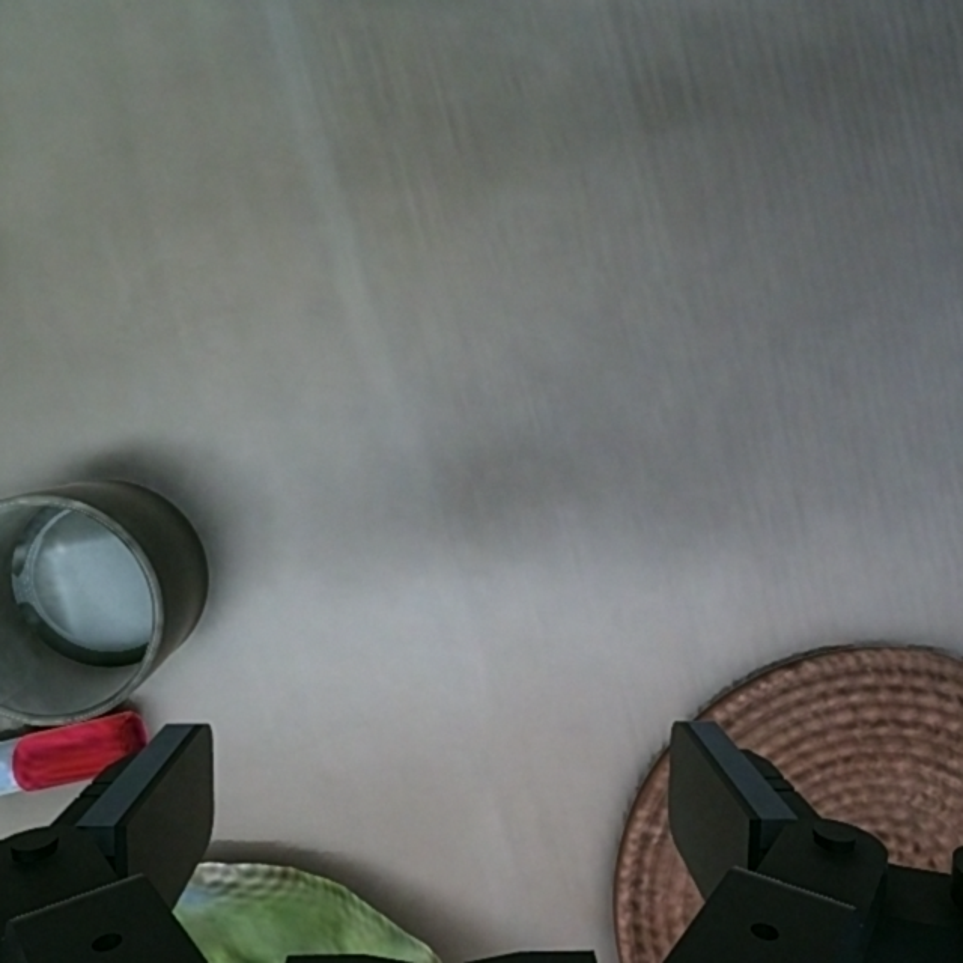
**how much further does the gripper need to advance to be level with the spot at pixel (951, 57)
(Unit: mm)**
90 mm

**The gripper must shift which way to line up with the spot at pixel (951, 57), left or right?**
Right

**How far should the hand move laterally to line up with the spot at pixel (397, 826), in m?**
Left 0.015 m

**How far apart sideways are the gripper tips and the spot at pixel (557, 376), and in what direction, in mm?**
Right 33 mm

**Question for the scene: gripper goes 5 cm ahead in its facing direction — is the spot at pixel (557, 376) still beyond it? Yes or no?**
Yes

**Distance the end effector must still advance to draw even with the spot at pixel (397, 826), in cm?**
9.8 cm

